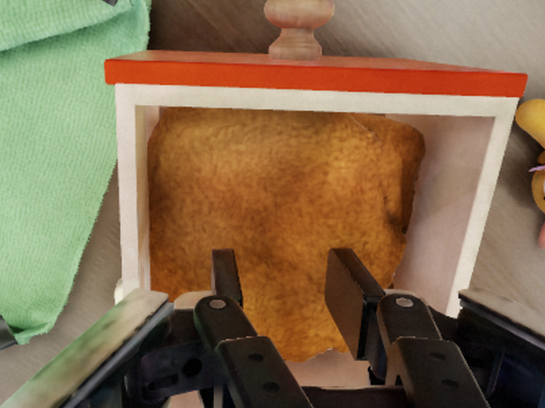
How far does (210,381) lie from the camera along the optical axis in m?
0.12

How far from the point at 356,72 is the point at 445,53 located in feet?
0.36

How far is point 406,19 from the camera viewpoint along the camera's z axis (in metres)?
0.23

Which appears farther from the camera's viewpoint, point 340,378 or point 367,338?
point 340,378

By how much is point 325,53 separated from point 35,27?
0.12 meters

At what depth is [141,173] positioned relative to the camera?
15.4 centimetres

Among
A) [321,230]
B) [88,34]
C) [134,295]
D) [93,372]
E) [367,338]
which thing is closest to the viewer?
[93,372]

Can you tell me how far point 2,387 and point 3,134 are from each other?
16.3 cm

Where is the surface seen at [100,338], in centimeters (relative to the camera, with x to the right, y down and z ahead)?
(-3.6, 2.8, 9.9)

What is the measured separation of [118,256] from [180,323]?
0.461ft

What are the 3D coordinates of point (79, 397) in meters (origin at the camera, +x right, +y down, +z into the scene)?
(-0.036, 0.036, 0.085)

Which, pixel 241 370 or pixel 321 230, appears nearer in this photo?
pixel 241 370

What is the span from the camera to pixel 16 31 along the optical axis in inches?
7.45

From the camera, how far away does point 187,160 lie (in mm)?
169

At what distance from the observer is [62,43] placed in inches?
8.09

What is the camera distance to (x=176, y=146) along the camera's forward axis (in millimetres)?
166

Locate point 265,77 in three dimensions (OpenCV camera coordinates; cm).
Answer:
(-0.3, -3.4, 13.8)

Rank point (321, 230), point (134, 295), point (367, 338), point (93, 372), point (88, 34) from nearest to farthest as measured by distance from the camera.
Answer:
1. point (93, 372)
2. point (134, 295)
3. point (367, 338)
4. point (321, 230)
5. point (88, 34)

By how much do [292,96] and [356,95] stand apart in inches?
0.70

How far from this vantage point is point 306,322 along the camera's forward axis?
195 mm

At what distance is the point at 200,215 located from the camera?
17.9 centimetres

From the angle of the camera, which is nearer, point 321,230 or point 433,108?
point 433,108

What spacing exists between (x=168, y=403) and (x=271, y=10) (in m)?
0.13
